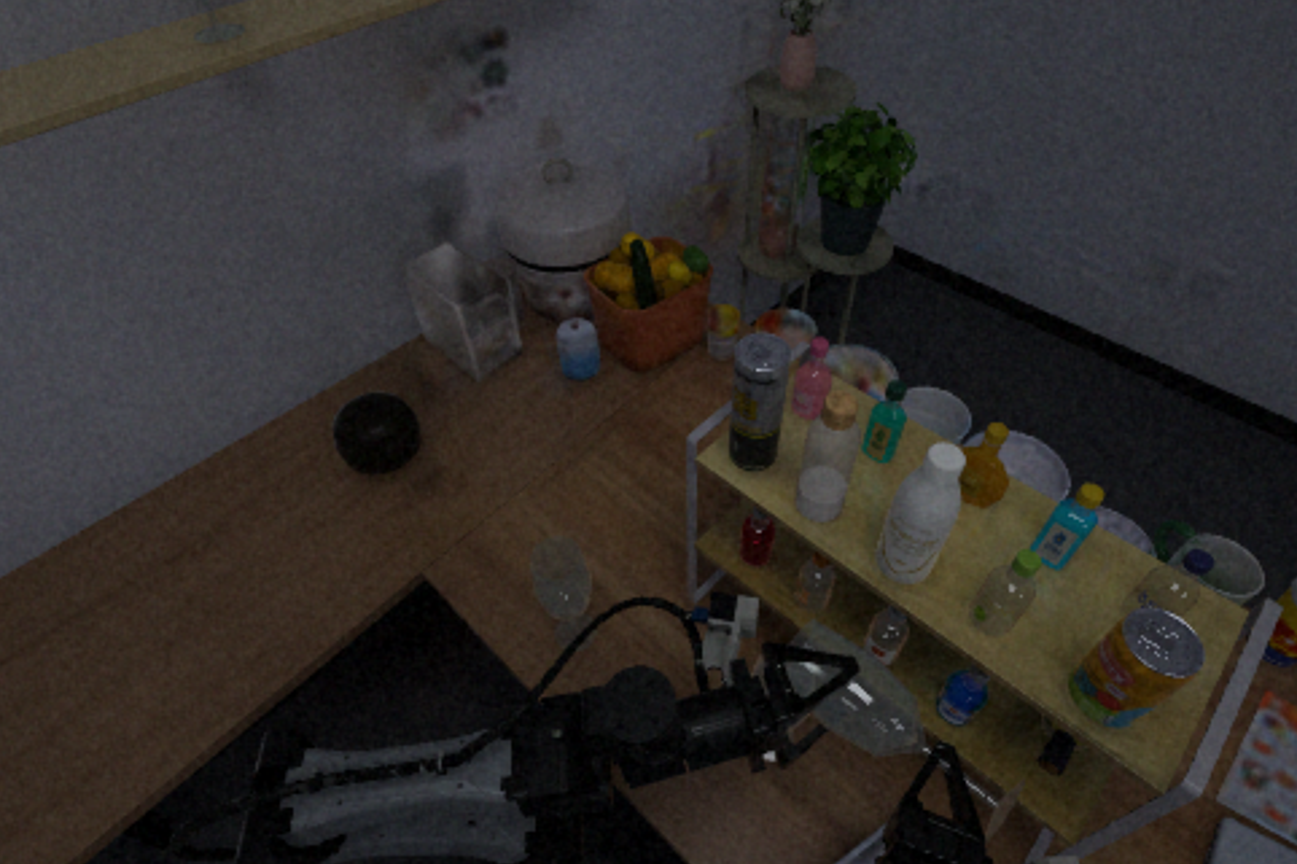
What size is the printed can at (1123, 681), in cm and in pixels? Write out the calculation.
Real size ≈ 10.7 cm
Opposite edges: (1089, 715), (1183, 622)
Apparent size = √((1183 - 1089)² + (715 - 622)²) = 132 px
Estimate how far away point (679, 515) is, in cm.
114.6
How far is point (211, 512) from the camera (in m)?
1.18
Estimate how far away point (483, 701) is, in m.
1.72
